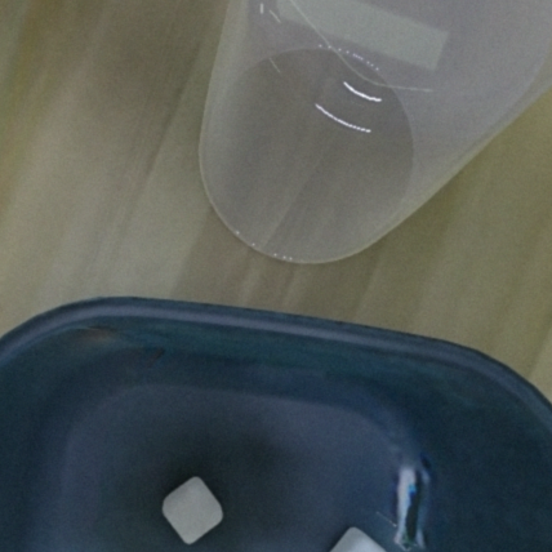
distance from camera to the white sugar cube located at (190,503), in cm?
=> 15.0 cm from the camera.
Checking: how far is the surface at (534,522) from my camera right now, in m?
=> It's about 0.136 m away.
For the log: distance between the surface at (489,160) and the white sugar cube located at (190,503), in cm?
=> They're about 16.4 cm apart.
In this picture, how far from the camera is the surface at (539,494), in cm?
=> Maybe 13.4 cm.
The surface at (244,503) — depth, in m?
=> The camera is 0.165 m from the surface at (244,503).
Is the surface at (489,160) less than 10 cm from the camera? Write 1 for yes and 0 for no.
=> 0
